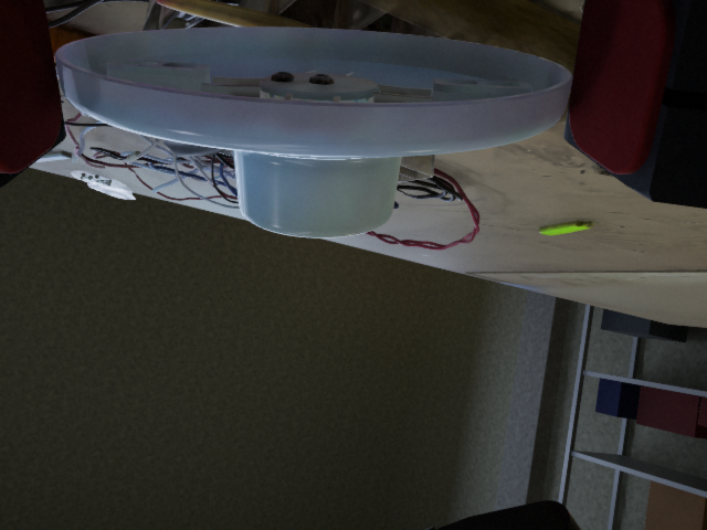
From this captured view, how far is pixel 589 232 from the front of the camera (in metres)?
1.112

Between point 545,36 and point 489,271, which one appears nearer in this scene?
point 545,36

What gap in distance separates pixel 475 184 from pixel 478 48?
0.731 meters

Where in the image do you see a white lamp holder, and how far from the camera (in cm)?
[331,126], 11.9 cm

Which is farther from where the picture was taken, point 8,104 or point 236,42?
point 236,42

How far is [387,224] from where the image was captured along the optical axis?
4.538 feet

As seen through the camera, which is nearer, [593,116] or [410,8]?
[593,116]

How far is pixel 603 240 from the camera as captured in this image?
1156 millimetres

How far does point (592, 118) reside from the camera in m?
0.145

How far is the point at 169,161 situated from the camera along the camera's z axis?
0.886 metres

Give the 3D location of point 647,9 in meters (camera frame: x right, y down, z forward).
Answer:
(0.050, -0.043, 0.124)

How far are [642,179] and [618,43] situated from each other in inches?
1.00

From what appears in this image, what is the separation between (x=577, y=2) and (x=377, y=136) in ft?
1.135

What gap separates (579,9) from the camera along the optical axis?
424 mm

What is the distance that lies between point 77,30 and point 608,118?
557mm

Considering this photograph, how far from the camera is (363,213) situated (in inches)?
6.61

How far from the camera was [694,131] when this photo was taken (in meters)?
0.125

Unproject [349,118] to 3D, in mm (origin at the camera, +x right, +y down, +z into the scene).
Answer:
(-1, -24, 119)
